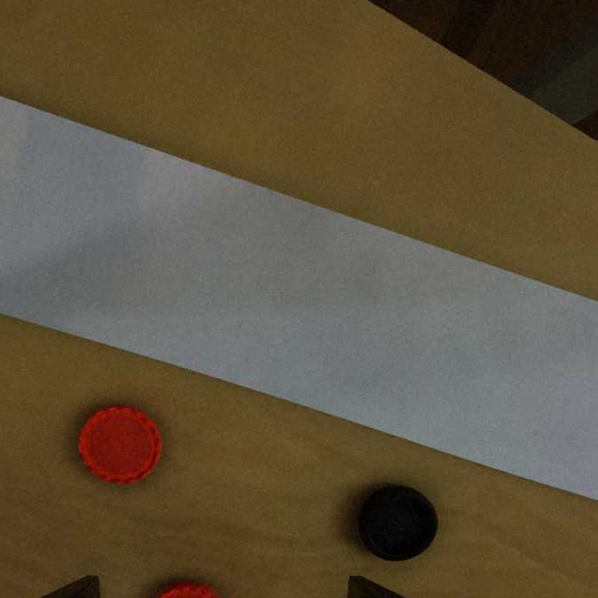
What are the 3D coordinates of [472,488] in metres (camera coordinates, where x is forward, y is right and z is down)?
(0.186, 0.071, 0.082)

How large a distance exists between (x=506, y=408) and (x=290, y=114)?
0.138 m

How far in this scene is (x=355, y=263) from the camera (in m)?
0.175

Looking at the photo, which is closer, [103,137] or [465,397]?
[103,137]

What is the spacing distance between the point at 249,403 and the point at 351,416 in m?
0.041

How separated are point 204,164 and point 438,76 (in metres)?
0.085

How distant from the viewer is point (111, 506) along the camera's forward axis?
15.9 centimetres

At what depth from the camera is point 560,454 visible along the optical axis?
190 mm

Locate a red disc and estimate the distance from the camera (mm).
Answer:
[111, 450], 154 mm

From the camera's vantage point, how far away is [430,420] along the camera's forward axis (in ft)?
0.593

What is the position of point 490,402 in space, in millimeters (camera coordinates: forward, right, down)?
(185, 73, 45)

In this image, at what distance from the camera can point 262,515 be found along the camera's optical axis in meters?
0.170

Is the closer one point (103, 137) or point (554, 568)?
point (103, 137)

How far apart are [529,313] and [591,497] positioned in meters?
0.084

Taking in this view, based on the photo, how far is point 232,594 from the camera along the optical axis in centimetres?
16.8

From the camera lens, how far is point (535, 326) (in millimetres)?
187

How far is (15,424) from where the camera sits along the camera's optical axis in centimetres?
15.3
